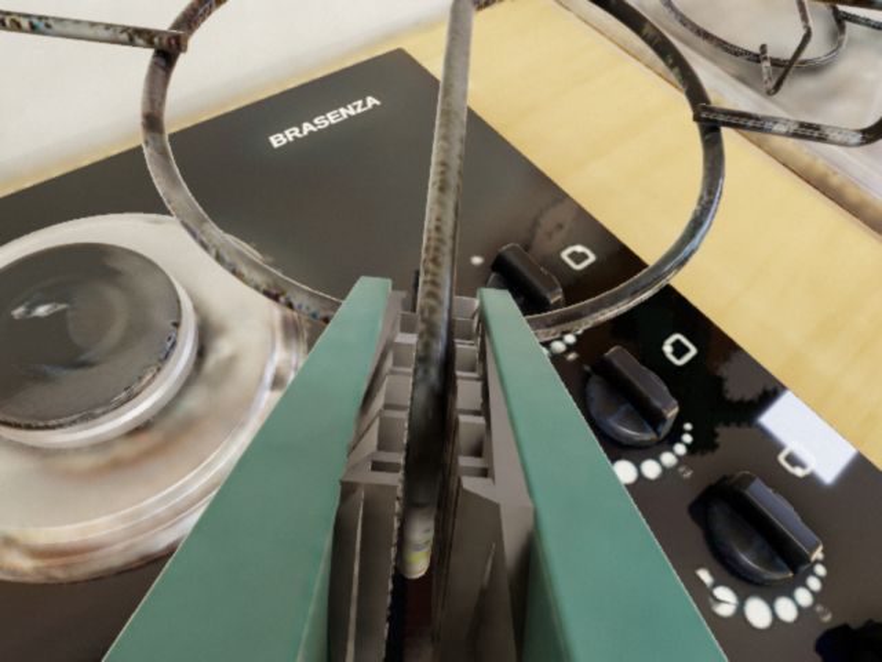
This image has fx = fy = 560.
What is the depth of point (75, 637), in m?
0.16
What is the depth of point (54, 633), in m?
0.16
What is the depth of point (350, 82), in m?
0.29
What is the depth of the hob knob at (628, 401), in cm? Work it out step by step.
Actual size ≈ 3.6 cm
Opposite edges: (592, 365), (664, 437)
Apparent size = sqrt((664 - 592)^2 + (437 - 365)^2) = 102 px
Depth = focal length * actual size / apparent size = 560 * 3.6 / 102 = 19.8 cm
